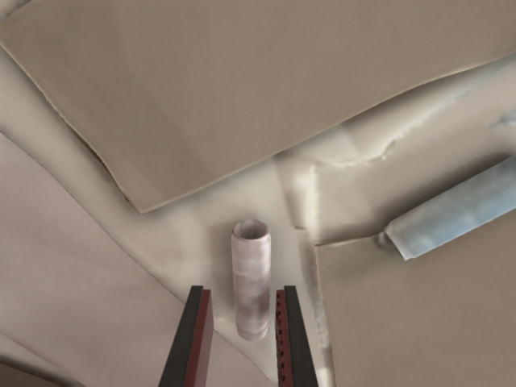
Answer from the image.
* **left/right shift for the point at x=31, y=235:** Left 0.087 m.
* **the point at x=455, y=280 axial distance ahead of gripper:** 0.014 m.
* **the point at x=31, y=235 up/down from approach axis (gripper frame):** Up 0.026 m.
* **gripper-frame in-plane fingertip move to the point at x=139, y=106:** Left 0.033 m, up 0.079 m.
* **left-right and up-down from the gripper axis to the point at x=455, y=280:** Right 0.091 m, up 0.004 m.
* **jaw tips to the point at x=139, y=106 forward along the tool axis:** 0.013 m.
